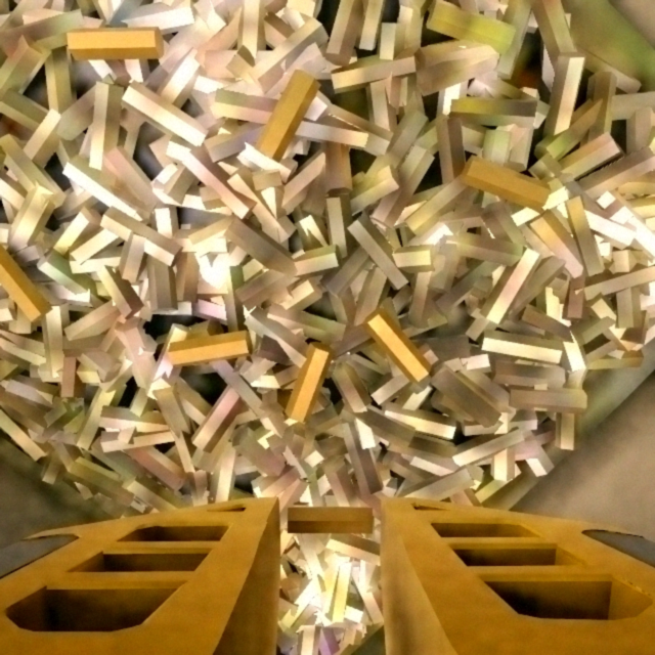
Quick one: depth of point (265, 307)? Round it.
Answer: 10 cm.
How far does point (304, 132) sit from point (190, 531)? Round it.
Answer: 6 cm.
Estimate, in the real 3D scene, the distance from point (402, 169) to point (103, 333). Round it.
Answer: 6 cm.
